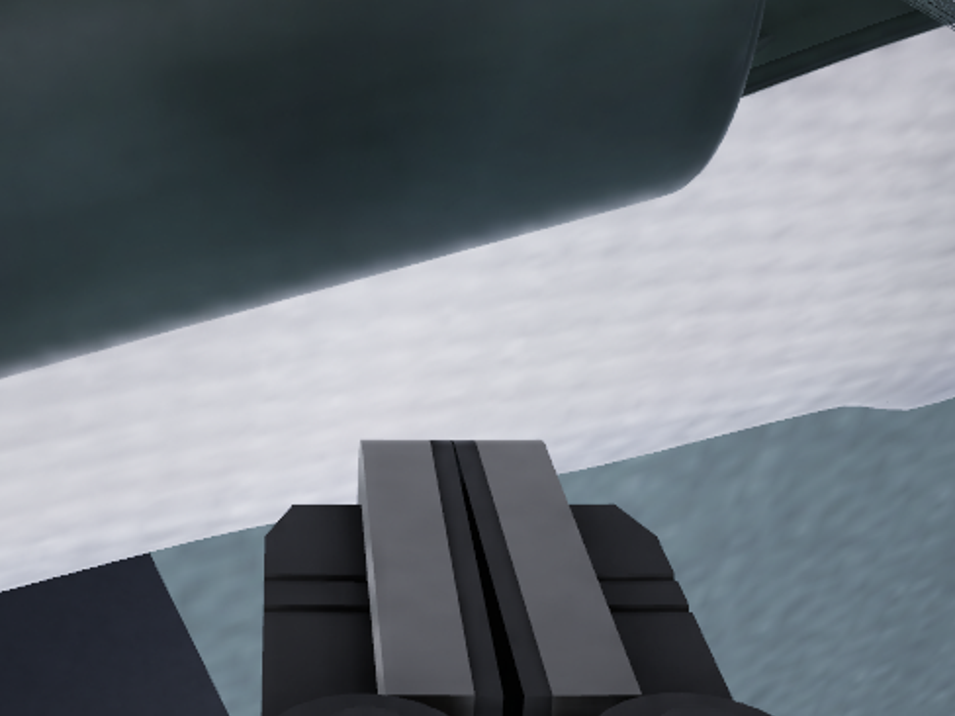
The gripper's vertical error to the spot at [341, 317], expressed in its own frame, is 4.1 centimeters down.
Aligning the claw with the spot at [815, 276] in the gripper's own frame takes 9.3 centimeters to the right and 5.0 centimeters down.
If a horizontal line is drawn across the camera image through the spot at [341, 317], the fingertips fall below it.
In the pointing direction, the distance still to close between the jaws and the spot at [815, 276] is 20.7 centimeters.
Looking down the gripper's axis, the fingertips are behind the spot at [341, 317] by 16.3 centimeters.
